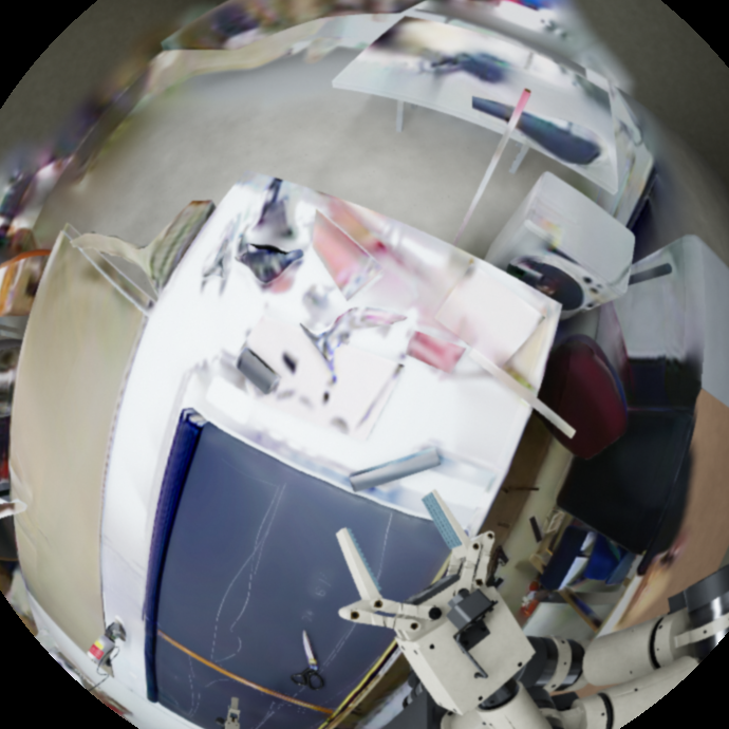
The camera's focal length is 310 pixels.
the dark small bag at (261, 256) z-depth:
68.3 cm.
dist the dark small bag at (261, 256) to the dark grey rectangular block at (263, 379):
29.3 cm.
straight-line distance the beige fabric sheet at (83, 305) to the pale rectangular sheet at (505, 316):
134.3 cm.
